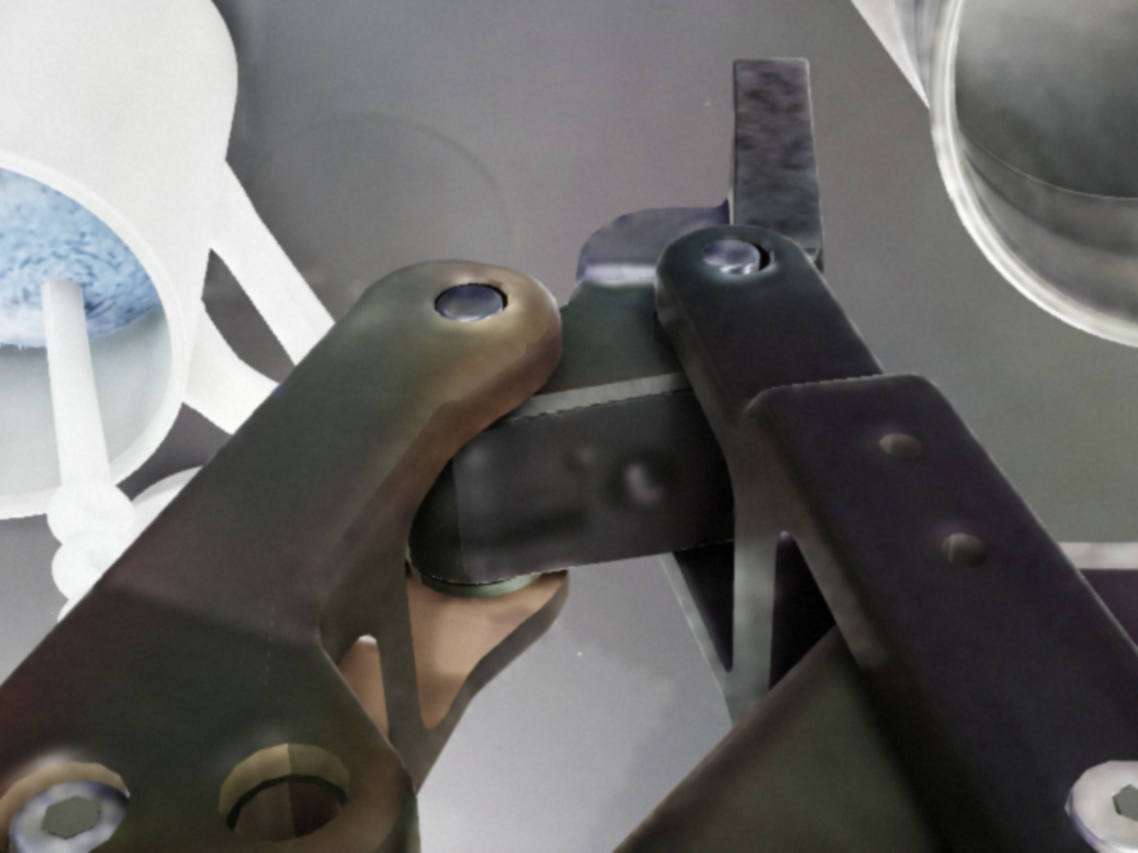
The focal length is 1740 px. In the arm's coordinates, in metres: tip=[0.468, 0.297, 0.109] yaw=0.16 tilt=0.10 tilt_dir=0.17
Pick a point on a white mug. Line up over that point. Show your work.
White mug: pixel (142, 145)
Spot straight below the gripper: (950, 31)
Gap right in the picture ≈ -0.124 m
Gap up in the picture ≈ -0.077 m
Picture right, in the arm's axes = (cos(yaw), sin(yaw)) = (cos(0.16), sin(0.16)) = (0.987, 0.159)
Picture up, in the arm's axes = (-sin(yaw), cos(yaw)) = (-0.159, 0.987)
Move = gap right × picture right + gap up × picture up = -0.124 × (0.987, 0.159) + (-0.077) × (-0.159, 0.987) = (-0.110, -0.096) m
Goal = tip + move = (0.468, 0.297) + (-0.110, -0.096) = (0.358, 0.201) m
Length of the move = √((-0.110)² + (-0.096)²) = 0.146 m
Lined up before the move (within 0.02 m)? 0.146 ≥ 0.02, so no
